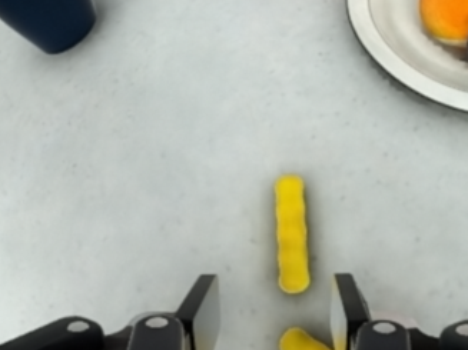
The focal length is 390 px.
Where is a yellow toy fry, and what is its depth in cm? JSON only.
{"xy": [291, 269], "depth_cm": 16.4}
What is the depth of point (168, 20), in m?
0.248
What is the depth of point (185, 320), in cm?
9.0
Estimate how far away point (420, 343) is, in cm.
8.1
